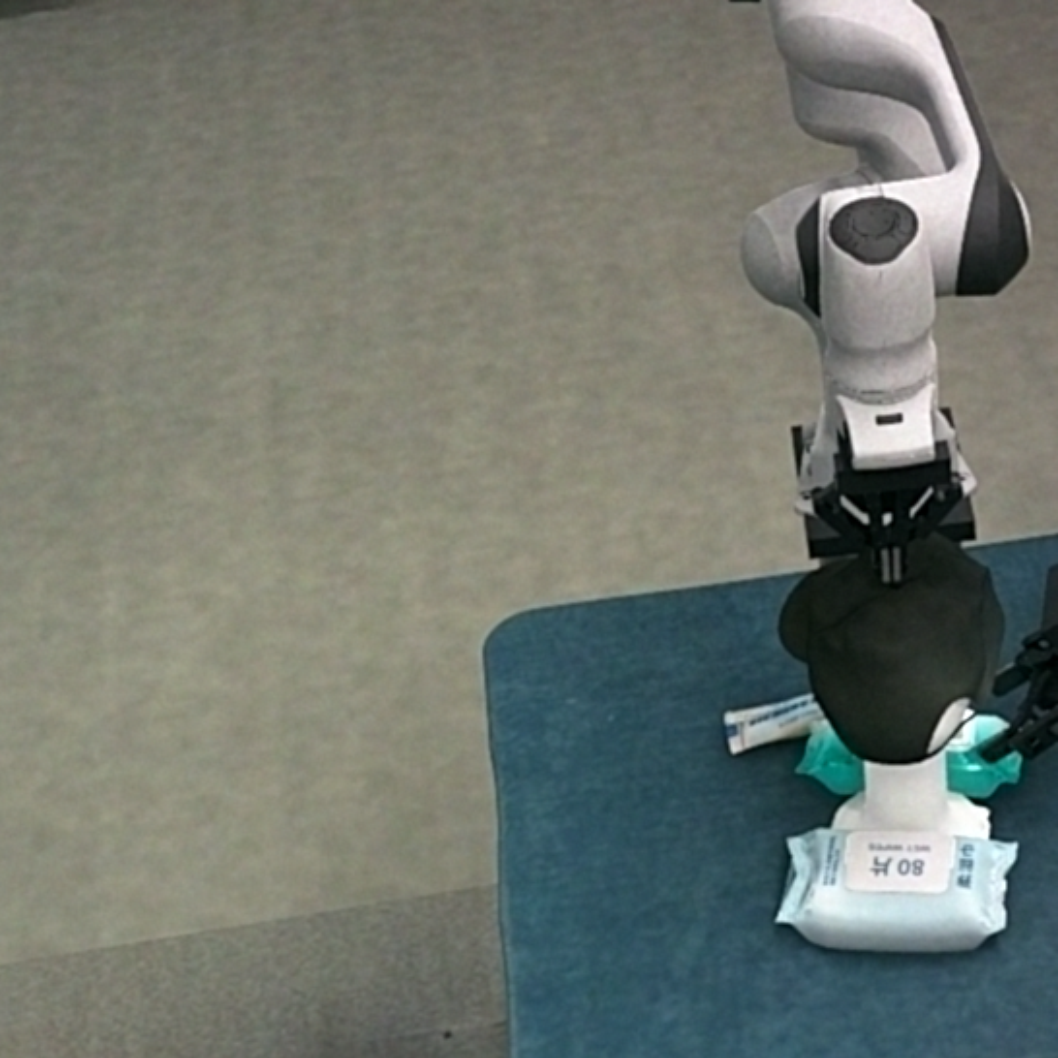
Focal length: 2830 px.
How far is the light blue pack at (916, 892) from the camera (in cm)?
247.8
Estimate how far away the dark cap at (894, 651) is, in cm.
251.7
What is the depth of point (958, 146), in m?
2.29
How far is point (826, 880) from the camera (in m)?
2.52
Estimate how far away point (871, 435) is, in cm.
222.9
